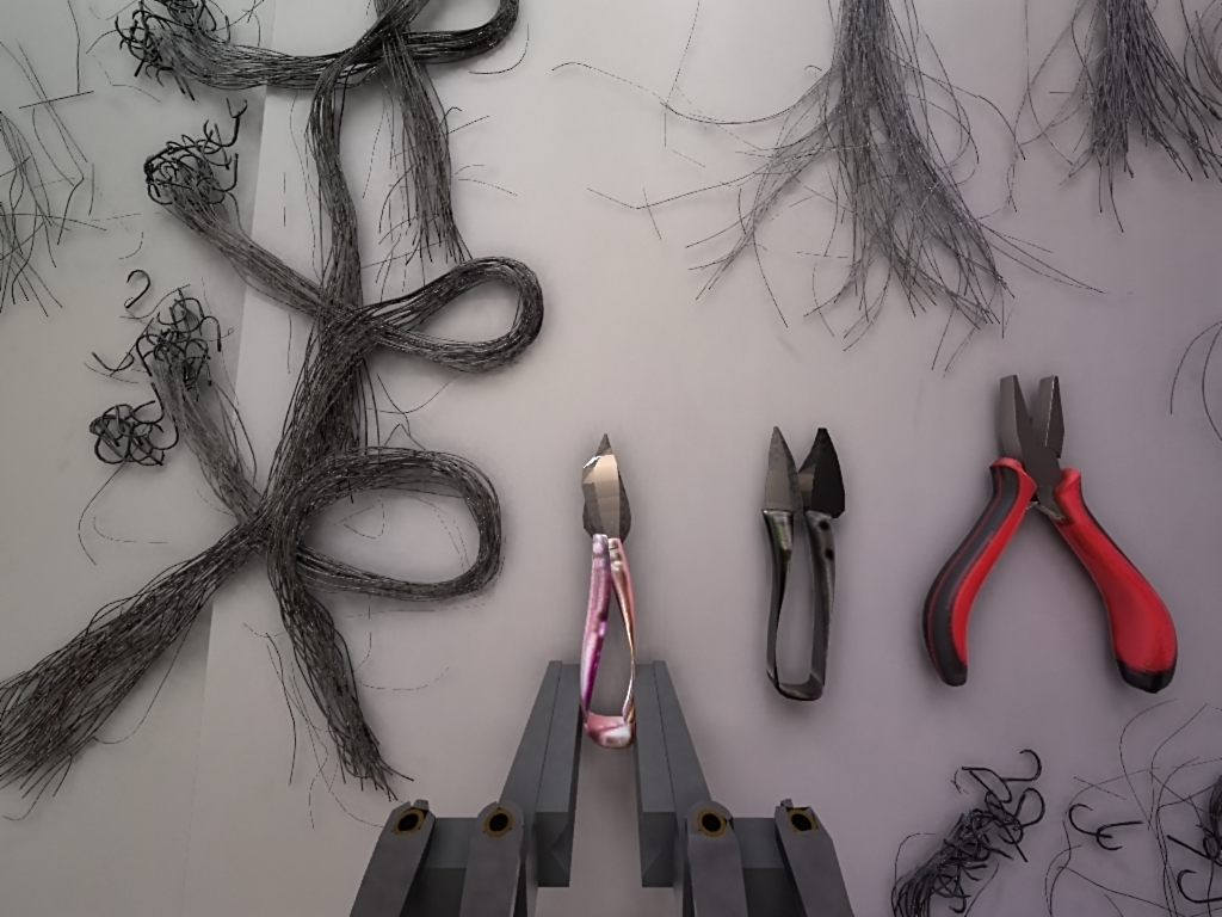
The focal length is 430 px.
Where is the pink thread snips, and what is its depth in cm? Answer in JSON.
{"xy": [616, 519], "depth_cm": 15.2}
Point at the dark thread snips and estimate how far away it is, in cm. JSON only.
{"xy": [824, 472], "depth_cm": 16.8}
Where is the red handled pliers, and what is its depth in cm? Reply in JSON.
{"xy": [944, 610], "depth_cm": 15.7}
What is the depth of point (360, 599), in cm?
17.0
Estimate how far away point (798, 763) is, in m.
0.166
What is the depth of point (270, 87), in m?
0.185
